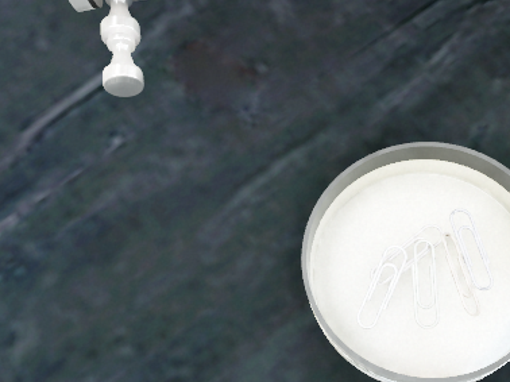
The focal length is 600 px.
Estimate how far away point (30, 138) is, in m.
0.226
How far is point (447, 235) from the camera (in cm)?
18.9
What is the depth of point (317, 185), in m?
0.205
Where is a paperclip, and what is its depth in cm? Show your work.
Position in the image: (456, 278)
Endpoints: (444, 232), (475, 317)
Size in the image = sqrt((475 - 444)^2 + (317 - 232)^2) = 90 px
Real size ≈ 2.8 cm
Distance from the camera = focal length * real size / size in the image = 600 * 2.8 / 90 = 18.7 cm
